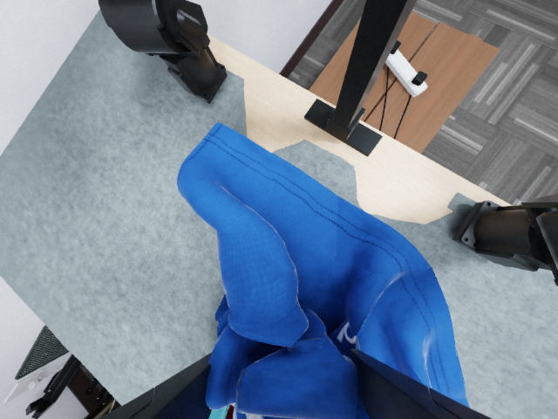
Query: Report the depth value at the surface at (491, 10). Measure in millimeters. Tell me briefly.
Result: It's 980 mm away.
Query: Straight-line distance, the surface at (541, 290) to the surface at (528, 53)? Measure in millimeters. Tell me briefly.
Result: I'd say 1542 mm.
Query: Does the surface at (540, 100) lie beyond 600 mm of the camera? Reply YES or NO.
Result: YES.
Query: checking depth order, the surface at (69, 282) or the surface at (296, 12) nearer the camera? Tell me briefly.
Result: Pretty sure it's the surface at (69, 282).
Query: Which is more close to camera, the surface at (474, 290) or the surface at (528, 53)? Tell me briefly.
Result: The surface at (474, 290), it seems.
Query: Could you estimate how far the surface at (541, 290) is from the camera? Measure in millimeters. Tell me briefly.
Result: Somewhere near 233 mm.
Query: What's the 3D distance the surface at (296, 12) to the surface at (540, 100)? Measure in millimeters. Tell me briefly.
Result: That's roughly 1353 mm.
